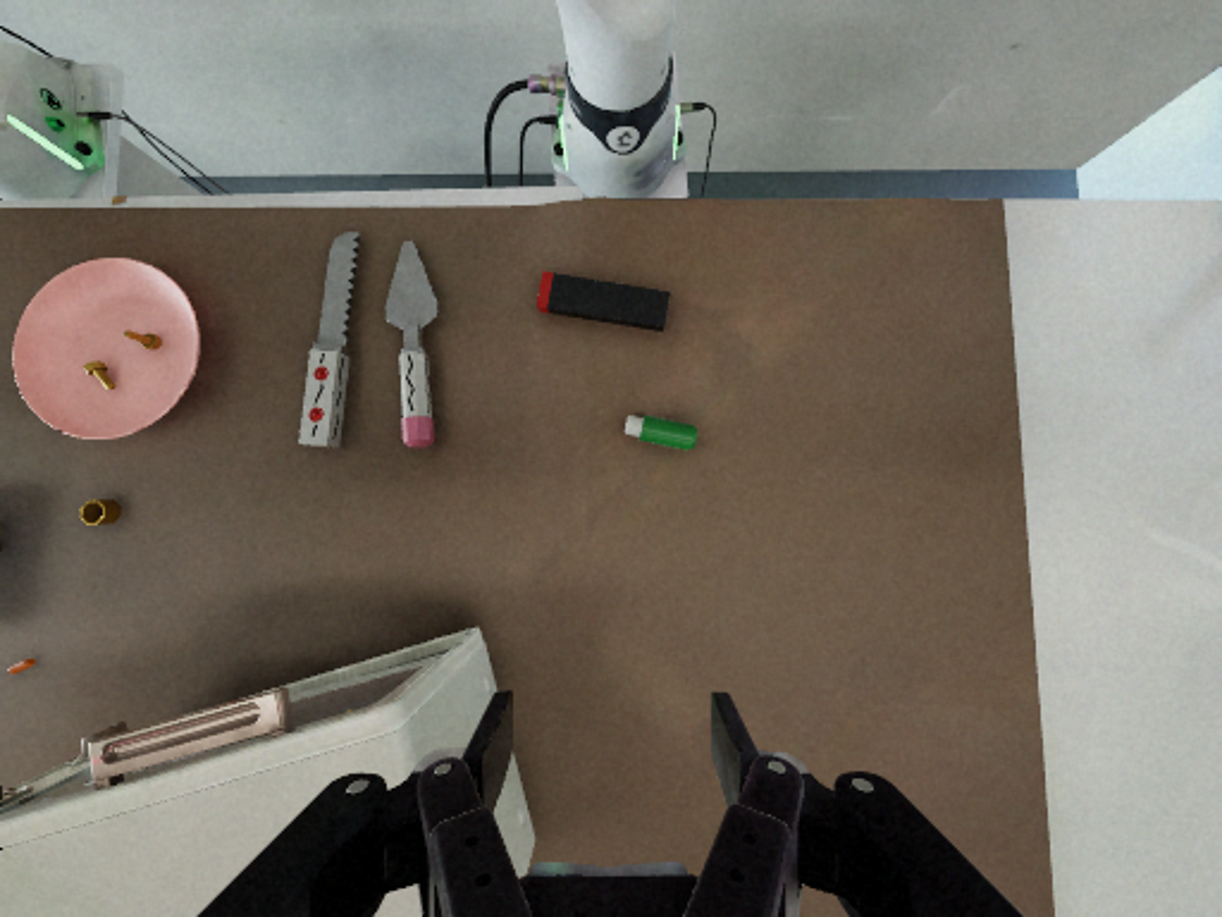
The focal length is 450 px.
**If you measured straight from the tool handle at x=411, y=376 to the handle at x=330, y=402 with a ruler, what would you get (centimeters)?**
approximately 9 cm

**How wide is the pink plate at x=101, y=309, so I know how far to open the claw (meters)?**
approximately 0.20 m

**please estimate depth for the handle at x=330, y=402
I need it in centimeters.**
approximately 48 cm

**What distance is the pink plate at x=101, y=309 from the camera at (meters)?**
approximately 0.51 m

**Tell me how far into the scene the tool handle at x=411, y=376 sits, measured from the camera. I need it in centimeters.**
approximately 48 cm

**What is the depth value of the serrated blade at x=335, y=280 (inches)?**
approximately 20 in

